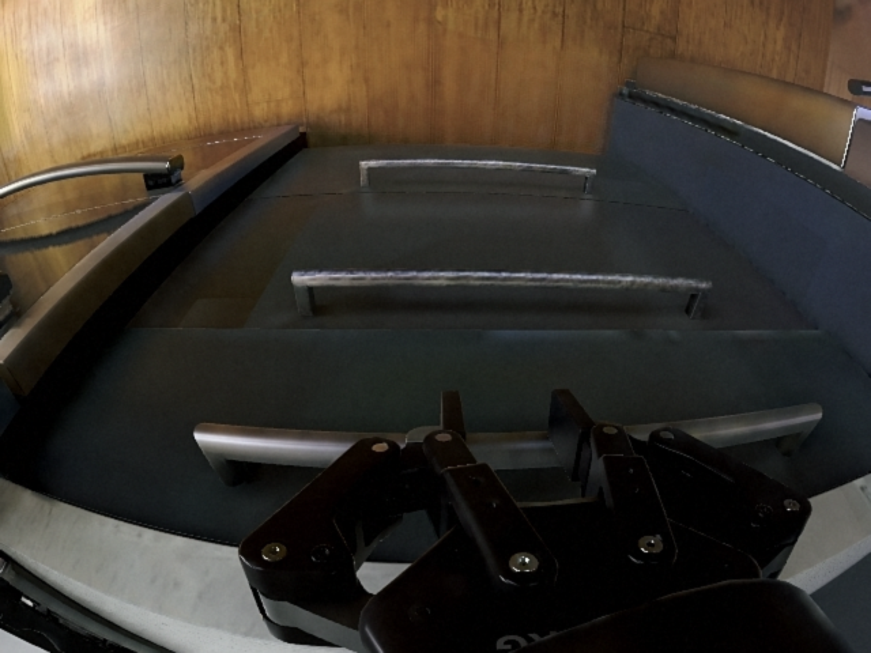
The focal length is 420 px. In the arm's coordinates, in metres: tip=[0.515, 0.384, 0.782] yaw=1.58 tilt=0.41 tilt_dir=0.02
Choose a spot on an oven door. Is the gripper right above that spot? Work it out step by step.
Oven door: at (75, 259)
Where the gripper would land: (445, 115)
Error right in the picture ≈ -0.358 m
Error up in the picture ≈ 0.008 m (measured in the arm's xy plane; from this camera angle, the point appears below the landing spot)
Picture right, in the arm's axes = (cos(yaw), sin(yaw)) = (cos(1.58), sin(1.58)) = (-0.009, 1.000)
Picture up, in the arm's axes = (-sin(yaw), cos(yaw)) = (-1.000, -0.009)
Move = error right × picture right + error up × picture up = -0.358 × (-0.009, 1.000) + 0.008 × (-1.000, -0.009) = (-0.005, -0.358) m
Target = tip + move = (0.515, 0.384) + (-0.005, -0.358) = (0.510, 0.026) m
Length of the move = √((-0.005)² + (-0.358)²) = 0.358 m
Lined up (within 0.02 m)? 0.358 ≥ 0.02, so no
